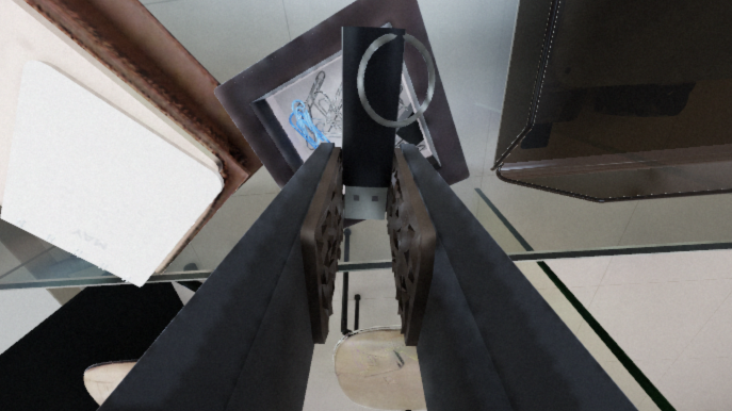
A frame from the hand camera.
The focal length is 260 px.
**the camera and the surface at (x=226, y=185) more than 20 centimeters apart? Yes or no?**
No.

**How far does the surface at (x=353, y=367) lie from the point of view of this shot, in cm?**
74.0 centimeters.

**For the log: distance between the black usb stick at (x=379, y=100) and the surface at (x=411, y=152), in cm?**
1.5 centimeters.

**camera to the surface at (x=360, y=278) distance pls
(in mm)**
1191 millimeters.

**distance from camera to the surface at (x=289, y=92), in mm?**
128 millimeters.

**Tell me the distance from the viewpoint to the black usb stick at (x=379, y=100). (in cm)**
6.0 centimeters.

